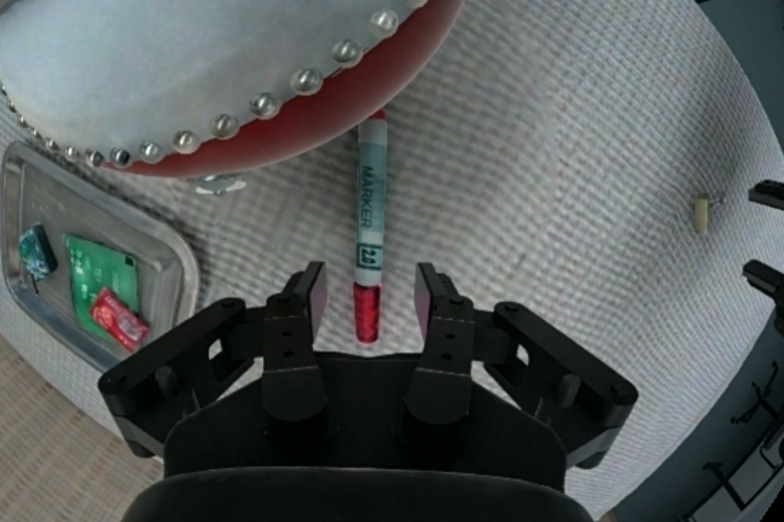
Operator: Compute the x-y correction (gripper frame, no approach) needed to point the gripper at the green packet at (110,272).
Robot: 21.2 cm left; 2.8 cm down
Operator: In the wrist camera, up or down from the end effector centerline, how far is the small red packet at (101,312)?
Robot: 6.2 cm down
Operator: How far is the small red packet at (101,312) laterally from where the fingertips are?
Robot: 22.6 cm left
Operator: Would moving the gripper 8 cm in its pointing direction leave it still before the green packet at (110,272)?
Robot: No
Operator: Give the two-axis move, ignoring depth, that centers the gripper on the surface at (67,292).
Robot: 29.5 cm left; 5.9 cm down
